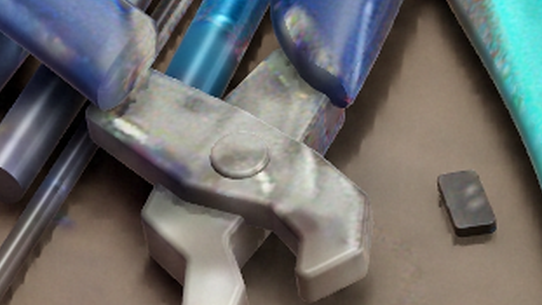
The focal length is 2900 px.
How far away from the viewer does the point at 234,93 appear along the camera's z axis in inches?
15.05

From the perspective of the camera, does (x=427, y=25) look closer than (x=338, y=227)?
No

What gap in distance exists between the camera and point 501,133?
38.4 cm

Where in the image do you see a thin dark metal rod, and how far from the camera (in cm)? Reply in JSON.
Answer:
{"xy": [46, 208], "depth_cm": 37.9}

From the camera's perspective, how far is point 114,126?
1.232 feet

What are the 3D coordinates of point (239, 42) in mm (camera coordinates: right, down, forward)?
(-4, -15, 392)

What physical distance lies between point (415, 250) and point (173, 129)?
3.5cm

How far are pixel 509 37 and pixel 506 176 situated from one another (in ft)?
0.061

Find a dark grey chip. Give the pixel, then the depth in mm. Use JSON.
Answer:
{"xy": [467, 203], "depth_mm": 373}

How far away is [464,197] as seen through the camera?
0.373 metres

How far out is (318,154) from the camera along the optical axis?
0.368 metres

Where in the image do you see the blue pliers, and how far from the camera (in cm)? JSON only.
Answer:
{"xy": [239, 161], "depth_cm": 36.8}

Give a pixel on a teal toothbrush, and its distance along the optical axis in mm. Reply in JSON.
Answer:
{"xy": [541, 86], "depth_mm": 374}

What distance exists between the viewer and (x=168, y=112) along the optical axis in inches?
14.81

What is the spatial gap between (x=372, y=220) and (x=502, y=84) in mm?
29

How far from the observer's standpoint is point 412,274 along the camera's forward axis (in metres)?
0.369

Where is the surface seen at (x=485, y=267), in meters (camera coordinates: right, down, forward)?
(0.027, 0.015, 0.368)

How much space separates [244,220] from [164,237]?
0.010 meters

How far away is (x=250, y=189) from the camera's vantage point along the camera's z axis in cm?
36.5
